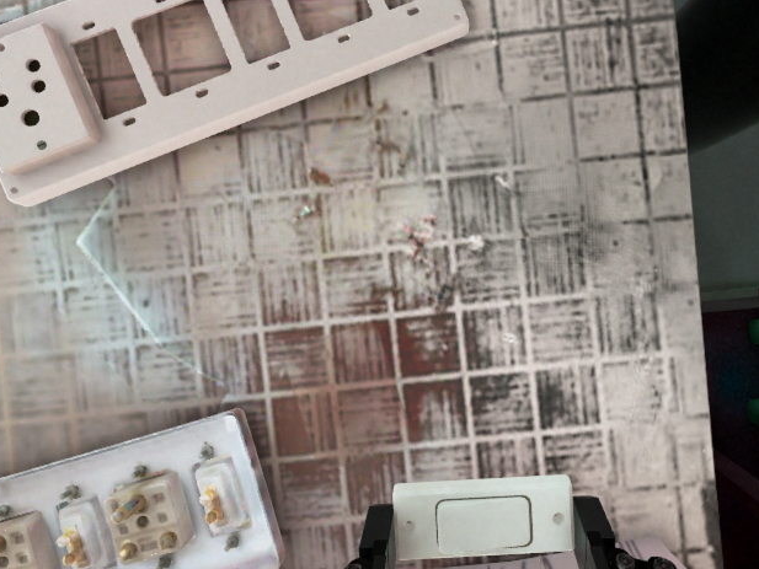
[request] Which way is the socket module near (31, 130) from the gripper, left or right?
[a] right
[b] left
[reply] b
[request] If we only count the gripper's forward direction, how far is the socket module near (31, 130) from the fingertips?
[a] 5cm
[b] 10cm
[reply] b
